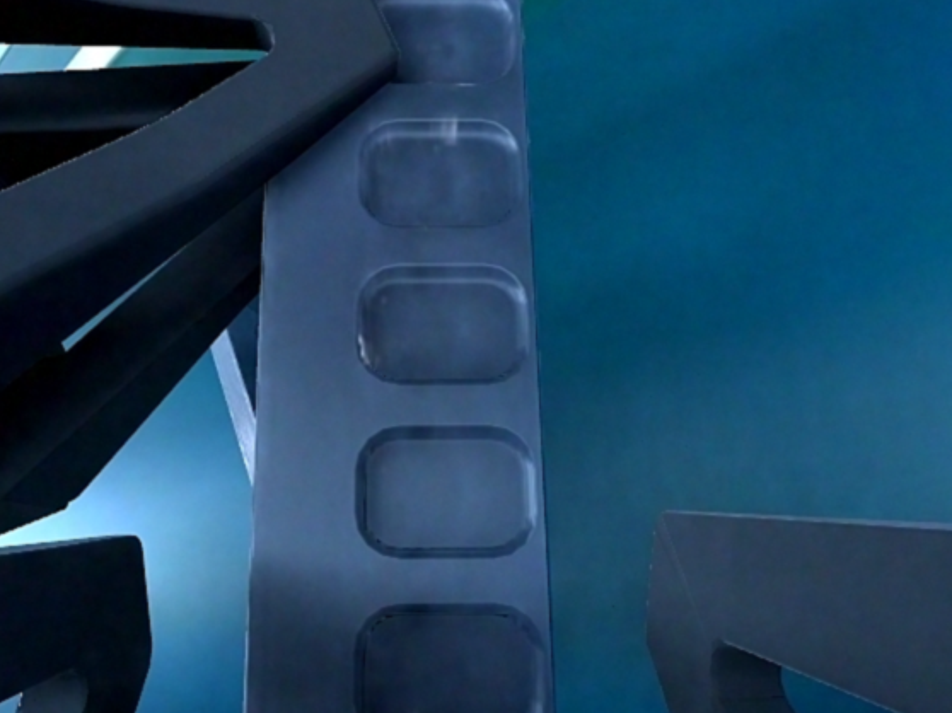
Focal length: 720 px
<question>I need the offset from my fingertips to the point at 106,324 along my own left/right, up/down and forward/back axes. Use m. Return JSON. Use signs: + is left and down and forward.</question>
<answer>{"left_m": 0.040, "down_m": -0.022, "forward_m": 0.031}</answer>
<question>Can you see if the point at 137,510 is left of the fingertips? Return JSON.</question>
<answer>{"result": true}</answer>
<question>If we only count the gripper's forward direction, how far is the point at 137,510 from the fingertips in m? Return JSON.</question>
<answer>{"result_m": 0.238}</answer>
